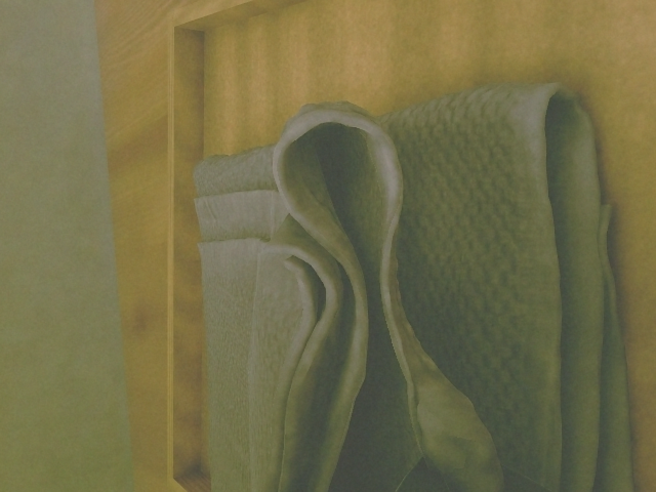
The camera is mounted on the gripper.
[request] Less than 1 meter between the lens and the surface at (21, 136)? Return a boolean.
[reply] True
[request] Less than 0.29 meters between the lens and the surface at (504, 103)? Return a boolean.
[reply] True
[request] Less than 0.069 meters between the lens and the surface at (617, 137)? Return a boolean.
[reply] False
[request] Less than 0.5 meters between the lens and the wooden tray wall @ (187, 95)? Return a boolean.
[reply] True
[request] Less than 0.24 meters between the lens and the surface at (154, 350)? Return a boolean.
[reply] False
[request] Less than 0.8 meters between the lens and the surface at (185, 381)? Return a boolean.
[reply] True
